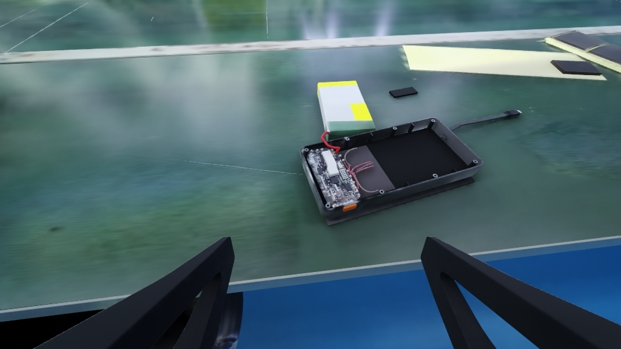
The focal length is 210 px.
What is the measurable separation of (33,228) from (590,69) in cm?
77.3

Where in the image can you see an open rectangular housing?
(419, 162)

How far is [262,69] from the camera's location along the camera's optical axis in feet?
1.21

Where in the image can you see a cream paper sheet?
[495, 60]

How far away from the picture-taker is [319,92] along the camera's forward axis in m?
0.30

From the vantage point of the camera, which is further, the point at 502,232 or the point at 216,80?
the point at 216,80

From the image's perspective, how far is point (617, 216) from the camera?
20.3 cm

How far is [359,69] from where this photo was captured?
369 mm

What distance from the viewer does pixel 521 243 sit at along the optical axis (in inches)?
7.34

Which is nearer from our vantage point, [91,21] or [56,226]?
[56,226]

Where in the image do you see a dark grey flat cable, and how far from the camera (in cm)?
[507, 113], 28.5 cm

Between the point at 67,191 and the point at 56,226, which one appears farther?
the point at 67,191

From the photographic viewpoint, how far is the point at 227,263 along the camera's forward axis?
0.308ft

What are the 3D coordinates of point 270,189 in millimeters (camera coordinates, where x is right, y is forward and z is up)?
(-41, 220, -16)

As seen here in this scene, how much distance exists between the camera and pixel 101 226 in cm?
19.5

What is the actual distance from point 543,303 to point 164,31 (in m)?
0.70

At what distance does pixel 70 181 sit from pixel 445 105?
1.534ft

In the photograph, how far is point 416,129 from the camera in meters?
0.26

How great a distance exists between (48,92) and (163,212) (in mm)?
328

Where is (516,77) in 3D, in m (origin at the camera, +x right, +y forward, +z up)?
(0.341, 0.353, 0.160)
